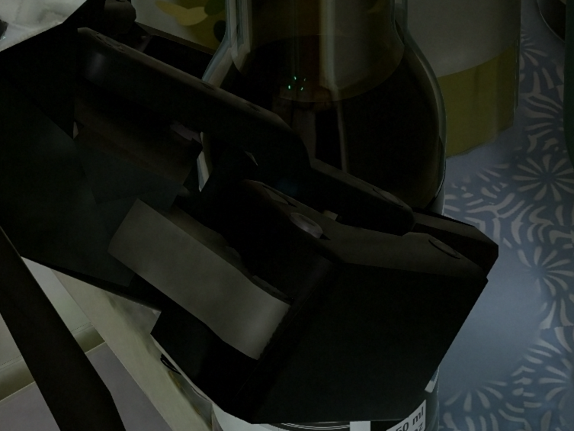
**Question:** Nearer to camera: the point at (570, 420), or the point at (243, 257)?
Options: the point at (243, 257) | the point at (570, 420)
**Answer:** the point at (243, 257)

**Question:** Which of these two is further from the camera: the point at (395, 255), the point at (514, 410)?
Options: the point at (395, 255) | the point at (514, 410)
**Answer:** the point at (514, 410)

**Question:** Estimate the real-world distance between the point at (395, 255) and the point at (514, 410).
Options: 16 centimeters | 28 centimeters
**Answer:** 16 centimeters

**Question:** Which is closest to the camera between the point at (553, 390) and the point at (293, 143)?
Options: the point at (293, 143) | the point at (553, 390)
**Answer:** the point at (293, 143)

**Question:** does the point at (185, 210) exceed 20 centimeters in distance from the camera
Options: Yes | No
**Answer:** Yes

